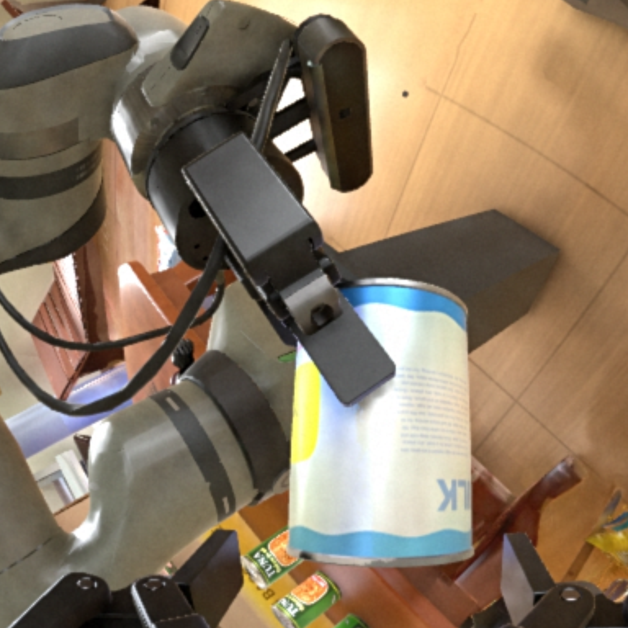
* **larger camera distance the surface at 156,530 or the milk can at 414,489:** the surface at 156,530
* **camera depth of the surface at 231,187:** 15.9 centimetres
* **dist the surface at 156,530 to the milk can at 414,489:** 20.6 centimetres
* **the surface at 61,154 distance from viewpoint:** 25.9 centimetres
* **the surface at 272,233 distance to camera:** 14.9 centimetres
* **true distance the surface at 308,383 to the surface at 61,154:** 22.0 centimetres
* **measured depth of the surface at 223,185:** 15.9 centimetres
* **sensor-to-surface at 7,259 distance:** 29.3 centimetres
